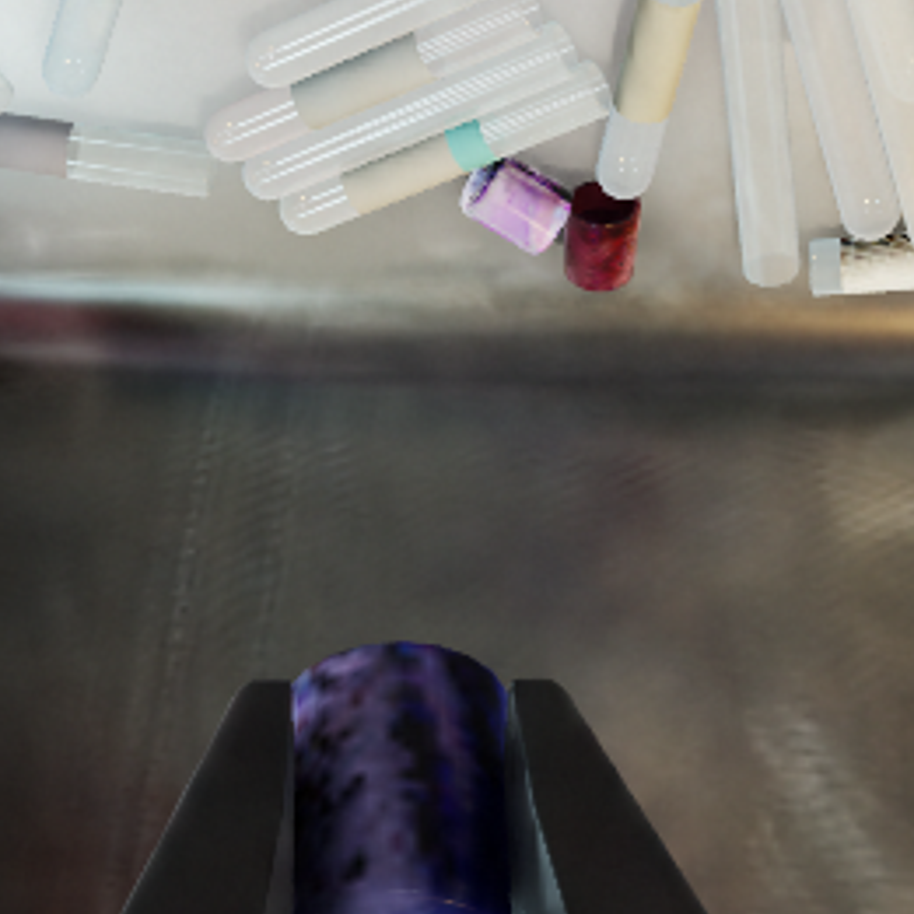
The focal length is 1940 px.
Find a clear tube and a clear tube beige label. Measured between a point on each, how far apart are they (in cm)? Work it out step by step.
Clear tube: at (348, 138), depth ≈ 40.7 cm
Clear tube beige label: at (428, 47), depth ≈ 38.9 cm
Gap in the image plane ≈ 2.2 cm
Depth gap = 40.7 - 38.9 = 1.8 cm
Total distance = √(gap in the image plane² + depth gap²) = √(2.2² + 1.8²) = 2.8 cm
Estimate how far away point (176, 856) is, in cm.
10.1
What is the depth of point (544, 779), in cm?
10.9
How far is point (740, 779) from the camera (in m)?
0.39
